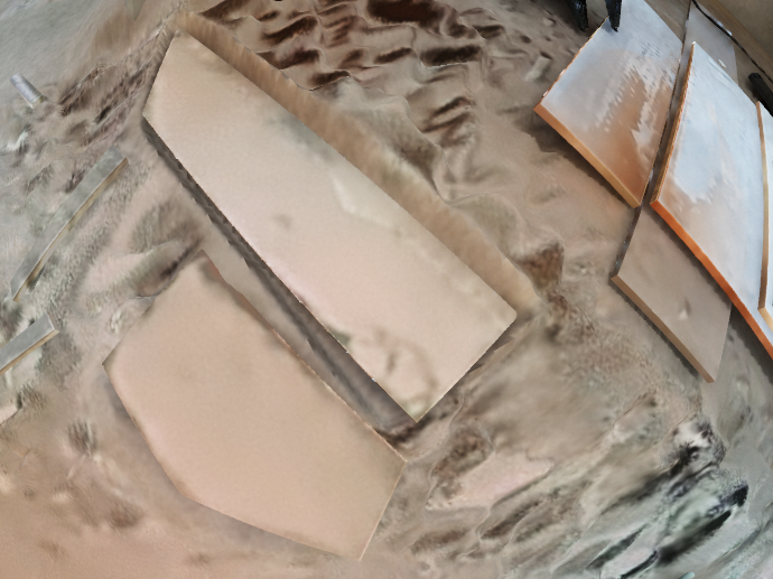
Can I get the width of the beige elongated slab near (309, 195)? Answer in a sentence.
My estimate is 0.082 metres.
Between the orange stained rectangular panel near (636, 76) and the beige elongated slab near (309, 195), what's the distance? Tell me briefly.
Close to 0.322 metres.
Can you see whether the orange stained rectangular panel near (636, 76) or the beige elongated slab near (309, 195) is farther from the camera? Answer in a sentence.
The orange stained rectangular panel lies farther out.
